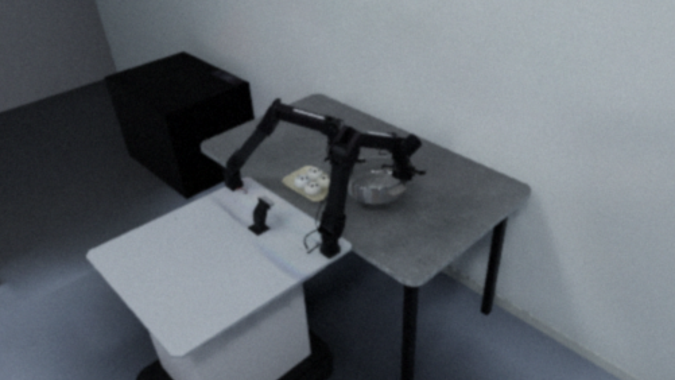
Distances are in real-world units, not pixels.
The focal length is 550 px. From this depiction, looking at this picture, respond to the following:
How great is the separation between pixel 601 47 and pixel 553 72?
19.9 centimetres

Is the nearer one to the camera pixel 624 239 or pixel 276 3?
pixel 624 239

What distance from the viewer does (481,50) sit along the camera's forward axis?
2.147 metres

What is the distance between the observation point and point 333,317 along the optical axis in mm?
2701

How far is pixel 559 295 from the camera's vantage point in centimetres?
238.7

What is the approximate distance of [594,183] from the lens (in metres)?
2.022

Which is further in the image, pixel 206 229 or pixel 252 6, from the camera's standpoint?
pixel 252 6

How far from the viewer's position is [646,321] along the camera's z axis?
6.919 feet

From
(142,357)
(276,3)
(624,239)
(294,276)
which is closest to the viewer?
(294,276)

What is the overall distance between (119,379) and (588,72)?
7.598 feet

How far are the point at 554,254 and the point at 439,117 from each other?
30.75 inches

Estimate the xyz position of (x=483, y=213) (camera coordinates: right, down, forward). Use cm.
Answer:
(57.1, 9.2, 211.5)

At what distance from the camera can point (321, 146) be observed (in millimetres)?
2590

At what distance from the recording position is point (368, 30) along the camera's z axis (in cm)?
256.8

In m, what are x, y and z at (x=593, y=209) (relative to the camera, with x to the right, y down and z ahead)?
(0.993, 0.076, 2.073)

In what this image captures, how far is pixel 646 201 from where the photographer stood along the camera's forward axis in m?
1.899

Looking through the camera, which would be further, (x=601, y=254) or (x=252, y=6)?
(x=252, y=6)

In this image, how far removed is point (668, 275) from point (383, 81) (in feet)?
4.841

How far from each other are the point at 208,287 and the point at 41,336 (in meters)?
1.381

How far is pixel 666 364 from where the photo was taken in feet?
6.967

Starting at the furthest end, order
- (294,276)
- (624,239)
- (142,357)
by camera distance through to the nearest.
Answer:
1. (142,357)
2. (624,239)
3. (294,276)

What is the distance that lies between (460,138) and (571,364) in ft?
3.728

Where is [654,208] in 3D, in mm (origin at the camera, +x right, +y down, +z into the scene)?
(1124, 64, 1887)
